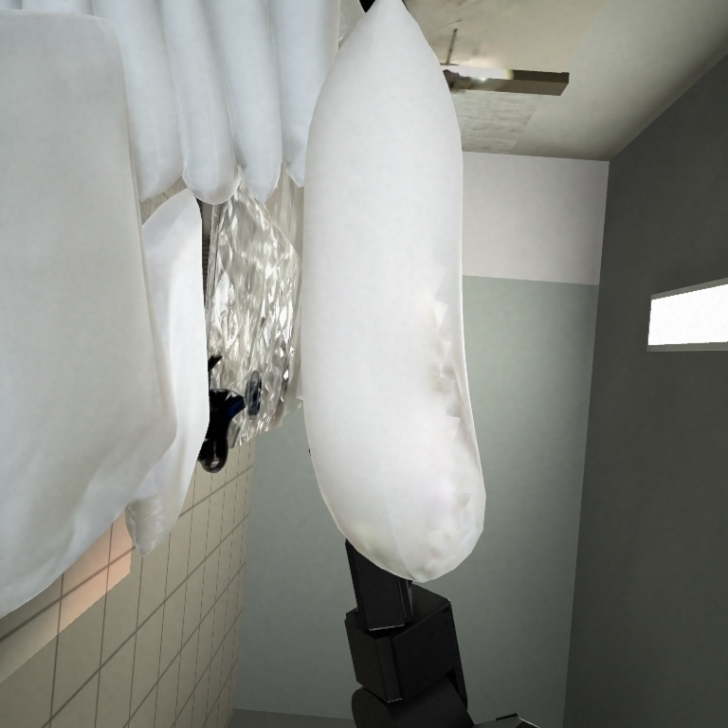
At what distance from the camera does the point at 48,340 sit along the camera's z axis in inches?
16.60

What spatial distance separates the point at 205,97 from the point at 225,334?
696 mm

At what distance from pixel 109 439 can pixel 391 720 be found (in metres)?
0.46

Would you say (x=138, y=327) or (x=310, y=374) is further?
(x=138, y=327)

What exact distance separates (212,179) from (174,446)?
0.30m

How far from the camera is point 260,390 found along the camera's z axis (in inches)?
57.83

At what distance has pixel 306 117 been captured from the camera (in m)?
0.60

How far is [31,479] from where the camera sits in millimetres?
426

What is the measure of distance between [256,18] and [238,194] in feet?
2.37

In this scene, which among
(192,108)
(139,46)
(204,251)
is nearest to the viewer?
(139,46)

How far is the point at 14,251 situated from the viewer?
15.13 inches

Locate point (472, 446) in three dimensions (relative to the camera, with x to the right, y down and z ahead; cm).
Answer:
(3.9, 2.9, 24.5)

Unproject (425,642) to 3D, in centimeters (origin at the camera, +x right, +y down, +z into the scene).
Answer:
(6.7, 30.4, 75.4)

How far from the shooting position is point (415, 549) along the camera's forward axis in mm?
230

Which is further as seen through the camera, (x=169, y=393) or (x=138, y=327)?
(x=169, y=393)

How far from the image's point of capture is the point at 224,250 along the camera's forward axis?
1.18m

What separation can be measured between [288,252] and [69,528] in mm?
1420

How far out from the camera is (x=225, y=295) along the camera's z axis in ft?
3.87

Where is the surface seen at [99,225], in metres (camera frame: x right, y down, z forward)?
(-0.175, -0.092, 0.455)

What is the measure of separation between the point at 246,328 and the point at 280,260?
0.33 meters

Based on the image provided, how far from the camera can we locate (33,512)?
43.5 centimetres

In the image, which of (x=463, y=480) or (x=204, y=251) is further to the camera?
(x=204, y=251)

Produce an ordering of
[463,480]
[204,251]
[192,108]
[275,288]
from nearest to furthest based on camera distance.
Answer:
[463,480], [192,108], [204,251], [275,288]
